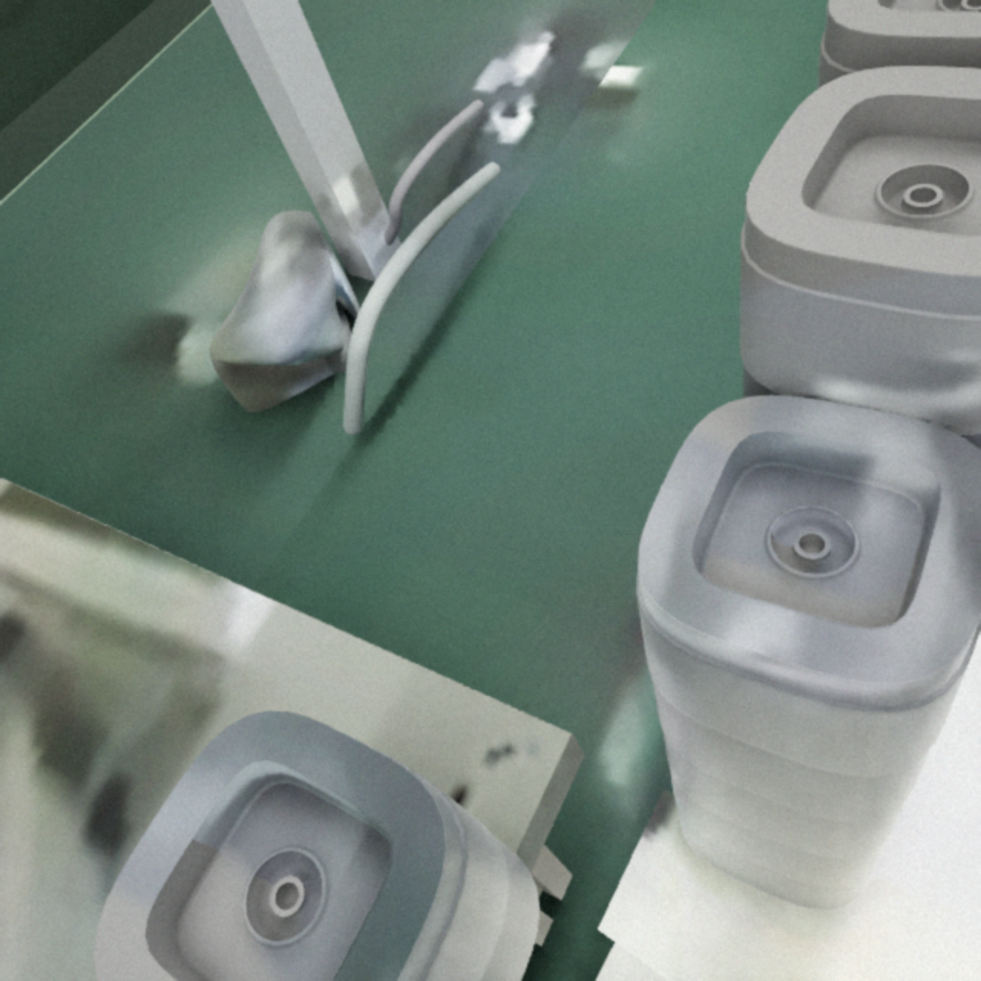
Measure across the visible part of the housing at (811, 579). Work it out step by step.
Actual size ≈ 9.1 cm
Endpoints: (773, 752), (850, 406)
Size in pixels = √((850 - 773)² + (752 - 406)²) = 354 px
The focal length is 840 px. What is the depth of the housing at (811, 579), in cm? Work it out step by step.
Depth = focal length · actual size / size in pixels = 840 · 9.1 / 354 = 21.6 cm
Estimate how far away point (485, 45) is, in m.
0.79
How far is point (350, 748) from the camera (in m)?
0.21
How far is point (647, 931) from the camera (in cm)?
35.1
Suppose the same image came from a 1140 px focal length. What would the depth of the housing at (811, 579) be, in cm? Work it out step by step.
Depth = focal length · actual size / size in pixels = 1140 · 9.1 / 354 = 29.3 cm
